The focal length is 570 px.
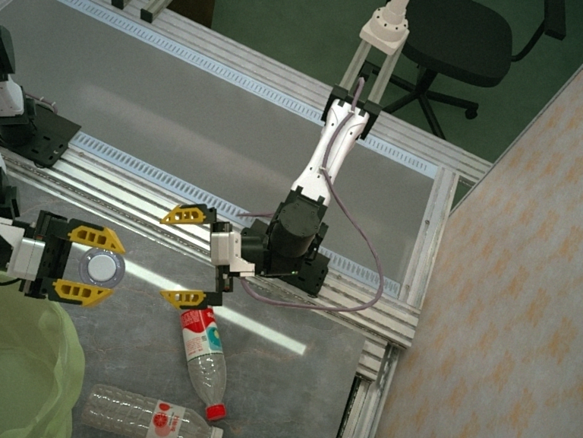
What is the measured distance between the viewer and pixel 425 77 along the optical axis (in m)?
2.48

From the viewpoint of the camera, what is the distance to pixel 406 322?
3.906 ft

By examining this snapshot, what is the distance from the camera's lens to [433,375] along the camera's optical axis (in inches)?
37.88

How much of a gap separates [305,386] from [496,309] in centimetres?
40.4

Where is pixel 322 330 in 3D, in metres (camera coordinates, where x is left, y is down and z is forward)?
(-0.061, 0.222, 1.132)

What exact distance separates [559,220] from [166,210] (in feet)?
2.50

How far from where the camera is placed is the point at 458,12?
7.675ft

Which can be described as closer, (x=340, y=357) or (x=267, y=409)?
(x=267, y=409)

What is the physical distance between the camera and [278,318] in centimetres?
112.3

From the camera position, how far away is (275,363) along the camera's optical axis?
3.524 feet

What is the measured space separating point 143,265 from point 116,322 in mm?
125

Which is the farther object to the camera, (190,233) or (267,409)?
(190,233)

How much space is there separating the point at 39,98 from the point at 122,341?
58.1cm

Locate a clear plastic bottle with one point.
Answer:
(144,414)

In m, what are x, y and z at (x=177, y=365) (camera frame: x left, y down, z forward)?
(0.207, 0.265, 1.028)

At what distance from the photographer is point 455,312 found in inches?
39.37

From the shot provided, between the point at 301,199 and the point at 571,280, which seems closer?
the point at 571,280

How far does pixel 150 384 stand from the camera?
1.00 m
